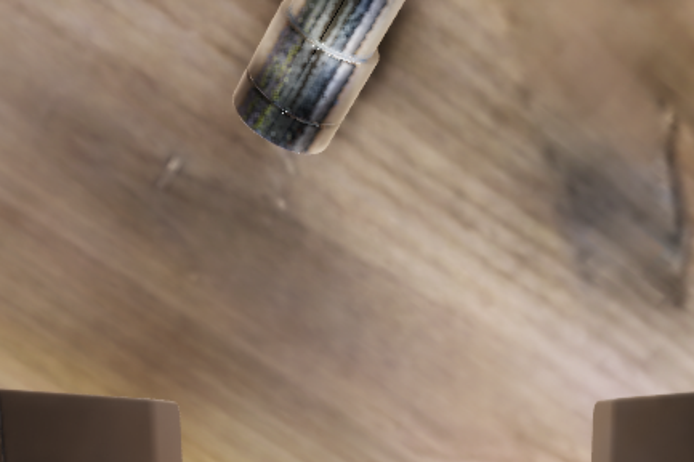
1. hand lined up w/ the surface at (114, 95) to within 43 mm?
Nope.
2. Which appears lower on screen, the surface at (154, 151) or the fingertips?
The fingertips are lower in the photo.
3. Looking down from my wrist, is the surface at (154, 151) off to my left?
Yep.
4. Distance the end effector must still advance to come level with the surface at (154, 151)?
Still 73 mm.
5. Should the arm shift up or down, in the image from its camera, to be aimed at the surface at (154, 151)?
Go up to aim at the surface at (154, 151).
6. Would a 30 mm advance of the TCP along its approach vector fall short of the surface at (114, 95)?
Yep.
